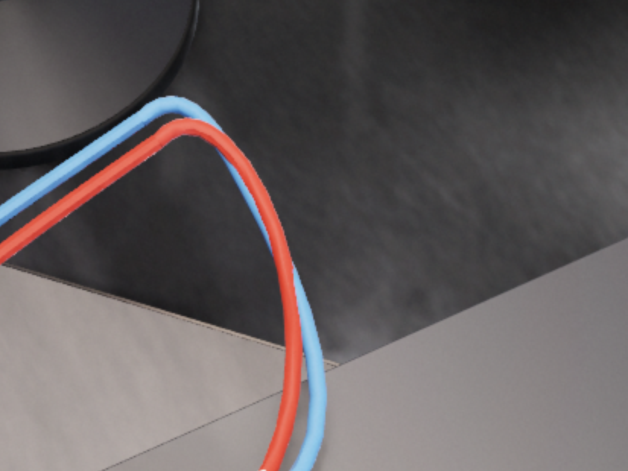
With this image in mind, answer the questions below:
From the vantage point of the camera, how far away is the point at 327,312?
5.175 feet

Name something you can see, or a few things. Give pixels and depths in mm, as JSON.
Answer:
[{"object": "stanchion", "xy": [73, 18], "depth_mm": 1667}]

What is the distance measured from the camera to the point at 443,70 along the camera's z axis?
170.6 cm

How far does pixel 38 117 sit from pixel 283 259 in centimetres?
105.2

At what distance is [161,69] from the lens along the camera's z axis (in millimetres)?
1669

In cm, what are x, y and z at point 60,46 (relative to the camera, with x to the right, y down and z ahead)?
(-23.7, -17.7, 165.4)

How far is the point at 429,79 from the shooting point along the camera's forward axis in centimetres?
170.0

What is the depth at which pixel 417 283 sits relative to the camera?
1593 mm

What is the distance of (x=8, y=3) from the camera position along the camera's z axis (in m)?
1.662

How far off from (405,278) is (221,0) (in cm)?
35.2

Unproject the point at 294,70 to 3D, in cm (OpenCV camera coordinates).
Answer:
(-1.9, -15.9, 170.2)

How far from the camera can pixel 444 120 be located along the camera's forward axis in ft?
5.504

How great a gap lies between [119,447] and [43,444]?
65mm

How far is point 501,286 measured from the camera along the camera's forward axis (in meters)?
1.594

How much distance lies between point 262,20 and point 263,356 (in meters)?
0.361
